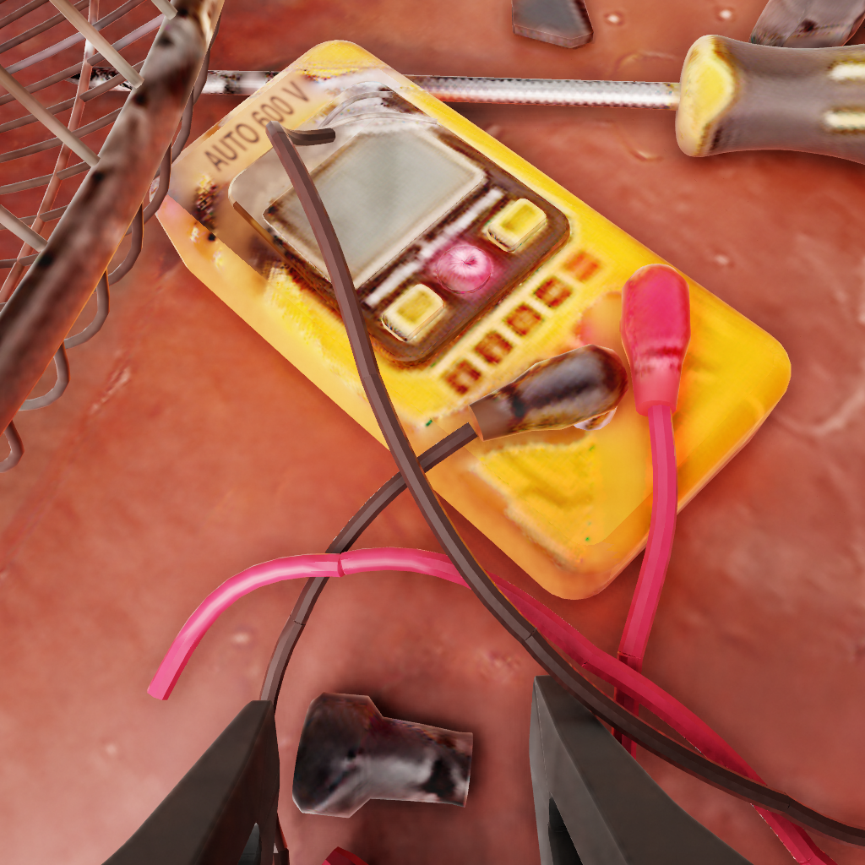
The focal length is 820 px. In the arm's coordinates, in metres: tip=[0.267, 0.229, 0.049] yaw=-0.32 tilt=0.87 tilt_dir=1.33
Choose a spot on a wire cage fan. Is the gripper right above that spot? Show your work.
Wire cage fan: at (84, 231)
Spot straight below the gripper: (410, 726)
Error right in the picture ≈ -0.030 m
Error up in the picture ≈ 0.049 m
Picture right, in the arm's axes = (cos(yaw), sin(yaw)) = (cos(-0.32), sin(-0.32)) = (0.949, -0.315)
Picture up, in the arm's axes = (-sin(yaw), cos(yaw)) = (0.315, 0.949)
Move = error right × picture right + error up × picture up = -0.030 × (0.949, -0.315) + 0.049 × (0.315, 0.949) = (-0.013, 0.056) m
New position = tip + move = (0.267, 0.229) + (-0.013, 0.056) = (0.254, 0.285) m
Length of the move = √((-0.013)² + 0.056²) = 0.057 m
Lined up (within 0.02 m)? 0.057 ≥ 0.02, so no
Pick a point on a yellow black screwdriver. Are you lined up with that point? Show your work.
Yellow black screwdriver: at (794, 109)
Spot straight below the gripper: (410, 726)
Error right in the picture ≈ 0.073 m
Error up in the picture ≈ 0.104 m
Picture right, in the arm's axes = (cos(yaw), sin(yaw)) = (cos(-0.32), sin(-0.32)) = (0.949, -0.315)
Picture up, in the arm's axes = (-sin(yaw), cos(yaw)) = (0.315, 0.949)
Move = error right × picture right + error up × picture up = 0.073 × (0.949, -0.315) + 0.104 × (0.315, 0.949) = (0.102, 0.076) m
New position = tip + move = (0.267, 0.229) + (0.102, 0.076) = (0.369, 0.305) m
Length of the move = √(0.102² + 0.076²) = 0.127 m
Lined up (within 0.02 m)? 0.127 ≥ 0.02, so no
